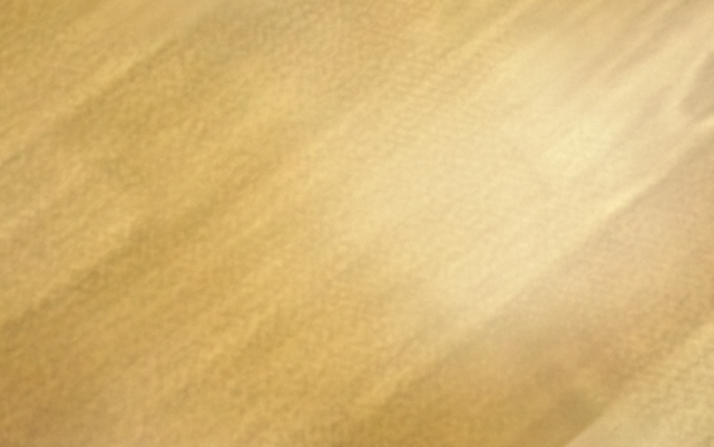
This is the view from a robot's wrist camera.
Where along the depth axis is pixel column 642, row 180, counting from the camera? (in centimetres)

19 centimeters

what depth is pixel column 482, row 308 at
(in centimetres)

18 centimeters

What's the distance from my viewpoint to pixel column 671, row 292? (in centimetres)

18 centimeters

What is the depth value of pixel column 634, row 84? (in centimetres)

19 centimeters

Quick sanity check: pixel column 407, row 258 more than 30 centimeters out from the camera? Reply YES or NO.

NO

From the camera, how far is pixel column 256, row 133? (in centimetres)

19 centimeters

